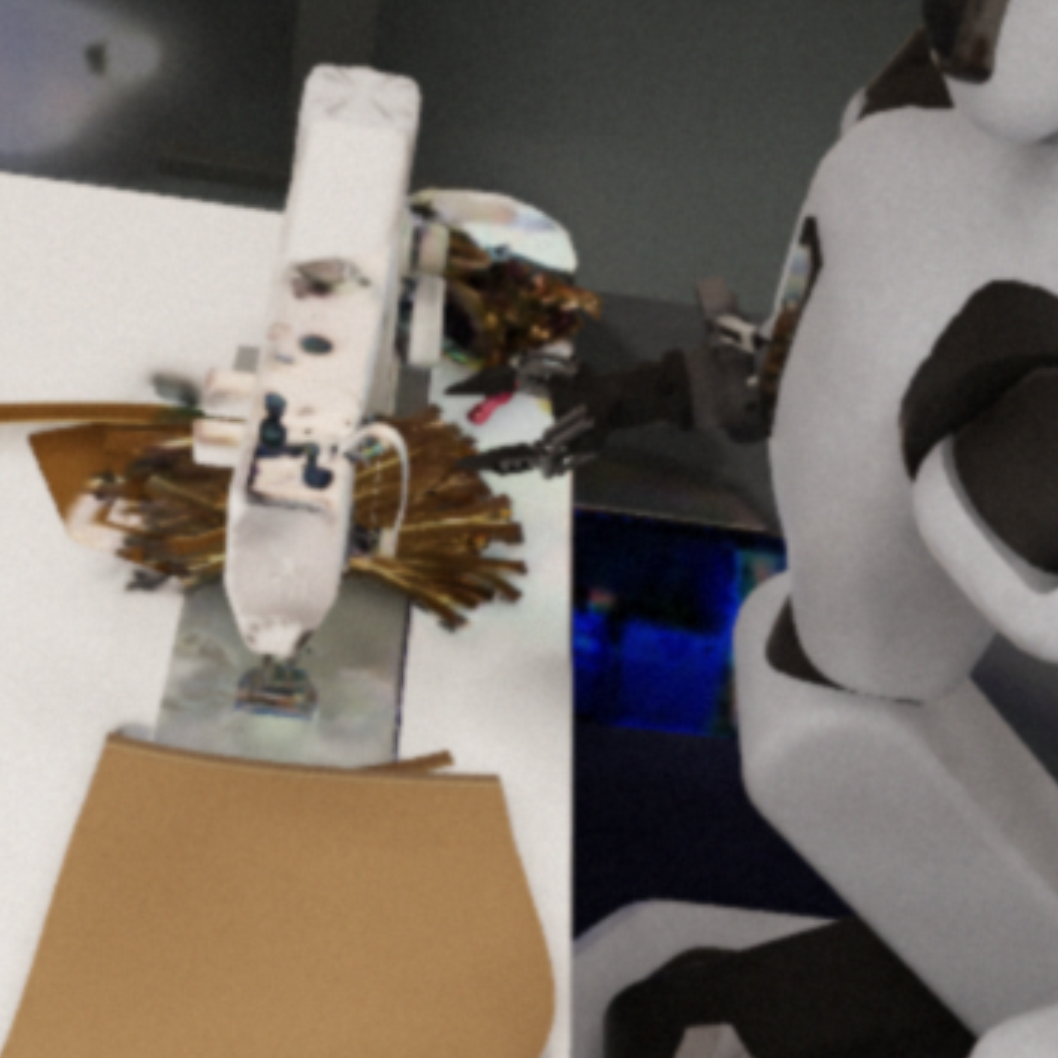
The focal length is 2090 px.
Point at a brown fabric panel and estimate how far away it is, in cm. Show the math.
Location: (215, 935)
Edge pixels: (42, 923), (541, 923)
Apparent span = 541 - 42 = 499 px
Real span ≈ 33.2 cm
Depth = focal length · real span / apparent span = 2090 · 33.2 / 499 = 139.1 cm
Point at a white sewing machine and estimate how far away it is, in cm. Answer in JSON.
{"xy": [336, 281], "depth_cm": 158.2}
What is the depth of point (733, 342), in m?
1.626
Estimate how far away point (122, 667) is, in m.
1.567
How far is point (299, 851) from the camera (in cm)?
144.3
